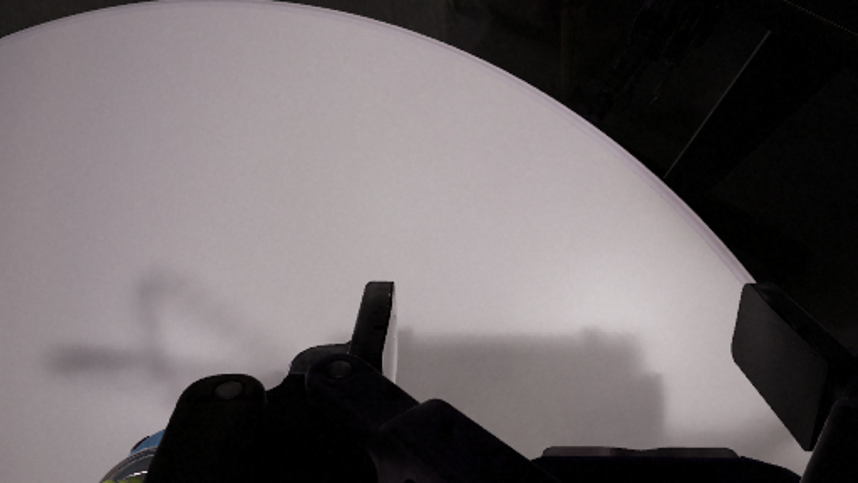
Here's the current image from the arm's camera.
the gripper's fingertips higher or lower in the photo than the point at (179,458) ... higher
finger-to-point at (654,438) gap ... 22.2 centimeters
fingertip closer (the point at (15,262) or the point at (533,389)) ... the point at (533,389)
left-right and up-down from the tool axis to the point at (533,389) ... 2.4 centimeters to the right, 14.0 centimeters down
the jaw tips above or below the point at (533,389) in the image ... above
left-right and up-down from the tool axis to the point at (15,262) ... 31.9 centimeters to the left, 10.2 centimeters down
